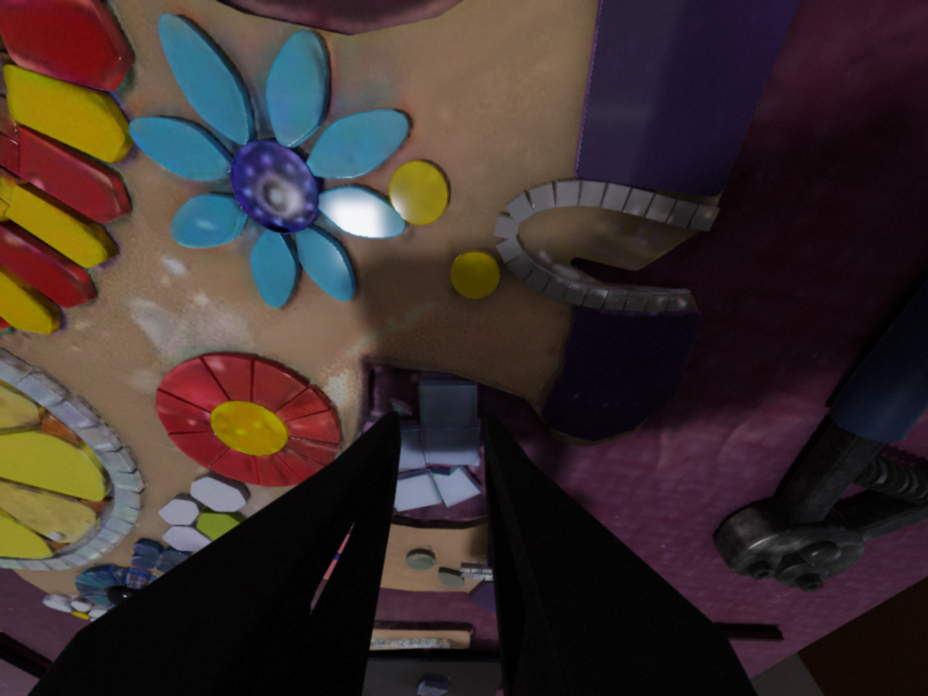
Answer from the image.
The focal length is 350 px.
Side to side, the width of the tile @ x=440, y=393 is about two centimetres.
